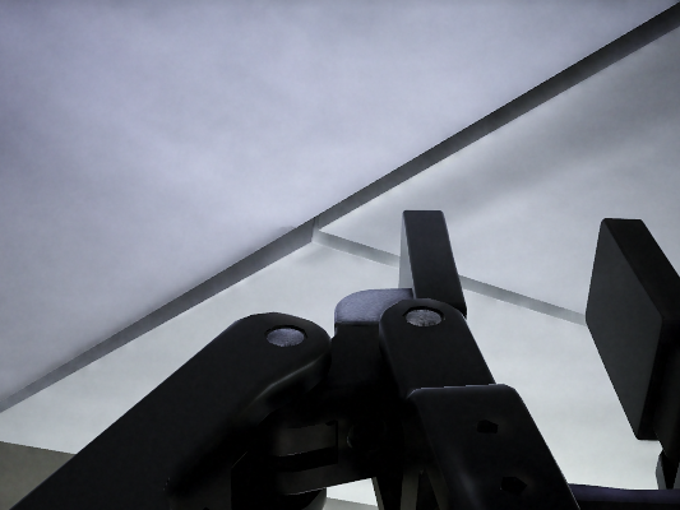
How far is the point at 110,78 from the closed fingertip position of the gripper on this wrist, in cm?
10.3

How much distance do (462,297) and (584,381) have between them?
0.940 feet

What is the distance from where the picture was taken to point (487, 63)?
0.195 meters

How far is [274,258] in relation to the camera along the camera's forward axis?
0.305 m

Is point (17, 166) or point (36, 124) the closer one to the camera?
point (36, 124)

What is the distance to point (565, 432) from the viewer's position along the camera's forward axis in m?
0.509

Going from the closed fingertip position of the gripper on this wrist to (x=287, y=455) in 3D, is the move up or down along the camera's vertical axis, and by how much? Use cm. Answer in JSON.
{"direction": "down", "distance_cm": 2.6}

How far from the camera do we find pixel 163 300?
0.373 m

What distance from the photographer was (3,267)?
1.159 feet

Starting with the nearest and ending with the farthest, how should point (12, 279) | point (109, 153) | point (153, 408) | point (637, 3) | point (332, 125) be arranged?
point (153, 408) < point (637, 3) < point (332, 125) < point (109, 153) < point (12, 279)

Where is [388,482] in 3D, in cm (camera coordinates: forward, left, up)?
(13.0, -0.7, -3.1)

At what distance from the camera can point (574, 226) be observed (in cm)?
26.2

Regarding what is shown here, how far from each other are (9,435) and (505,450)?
69.1cm

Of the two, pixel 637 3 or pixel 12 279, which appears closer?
pixel 637 3

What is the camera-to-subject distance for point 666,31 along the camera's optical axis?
17.6cm

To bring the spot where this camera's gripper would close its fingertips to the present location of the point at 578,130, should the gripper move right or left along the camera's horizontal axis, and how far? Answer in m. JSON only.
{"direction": "right", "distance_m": 0.021}

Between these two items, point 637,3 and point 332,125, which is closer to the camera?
point 637,3

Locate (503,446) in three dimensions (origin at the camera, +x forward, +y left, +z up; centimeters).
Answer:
(9.5, -1.6, -1.9)

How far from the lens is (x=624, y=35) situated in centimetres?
18.6

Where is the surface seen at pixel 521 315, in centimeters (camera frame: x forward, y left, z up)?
(33.1, -6.3, -2.1)

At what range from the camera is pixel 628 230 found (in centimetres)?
16.2

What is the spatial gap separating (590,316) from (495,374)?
0.241 metres

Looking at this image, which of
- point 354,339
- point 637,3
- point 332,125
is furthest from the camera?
point 332,125

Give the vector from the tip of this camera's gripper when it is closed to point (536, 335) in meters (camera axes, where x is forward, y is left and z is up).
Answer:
(0.179, -0.040, -0.029)

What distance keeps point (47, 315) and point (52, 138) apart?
0.181 m

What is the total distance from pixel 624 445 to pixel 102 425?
13.16 inches

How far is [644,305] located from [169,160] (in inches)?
5.78
